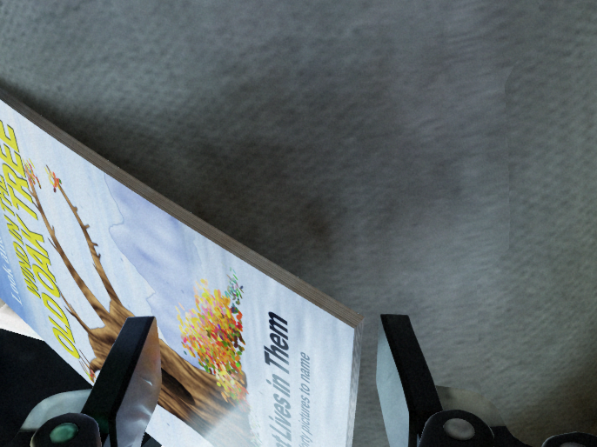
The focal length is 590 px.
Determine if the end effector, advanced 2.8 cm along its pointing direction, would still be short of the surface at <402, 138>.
no

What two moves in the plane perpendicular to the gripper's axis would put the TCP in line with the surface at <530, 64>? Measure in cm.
right 6.5, up 7.0

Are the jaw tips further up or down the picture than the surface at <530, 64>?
down

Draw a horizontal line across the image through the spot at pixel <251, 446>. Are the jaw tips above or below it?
above

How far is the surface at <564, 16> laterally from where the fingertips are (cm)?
right 7.2

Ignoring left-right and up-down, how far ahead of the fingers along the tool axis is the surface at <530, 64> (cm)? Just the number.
1.6

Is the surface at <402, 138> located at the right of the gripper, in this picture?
yes

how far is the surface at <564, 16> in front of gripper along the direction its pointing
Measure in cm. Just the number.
1.6

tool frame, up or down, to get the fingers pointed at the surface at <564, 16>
up

